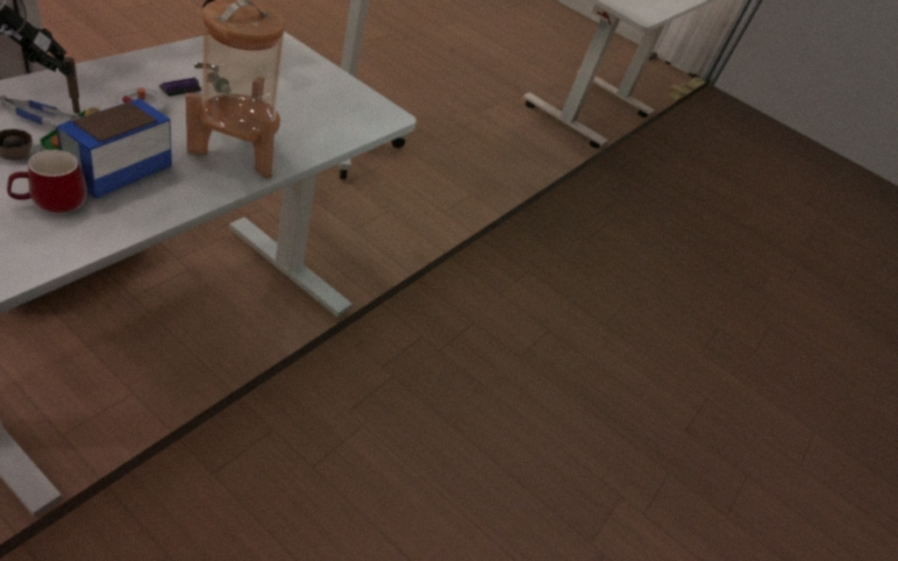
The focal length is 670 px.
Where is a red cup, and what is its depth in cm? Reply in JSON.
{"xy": [51, 188], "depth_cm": 119.5}
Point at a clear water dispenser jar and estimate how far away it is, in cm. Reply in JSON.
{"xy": [248, 78], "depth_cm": 130.5}
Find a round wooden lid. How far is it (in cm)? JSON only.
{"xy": [241, 24], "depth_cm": 126.6}
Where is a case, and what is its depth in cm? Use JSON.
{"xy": [152, 143], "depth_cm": 133.4}
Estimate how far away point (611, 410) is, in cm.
223.6
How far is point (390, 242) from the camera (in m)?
2.560
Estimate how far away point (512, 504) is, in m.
1.893
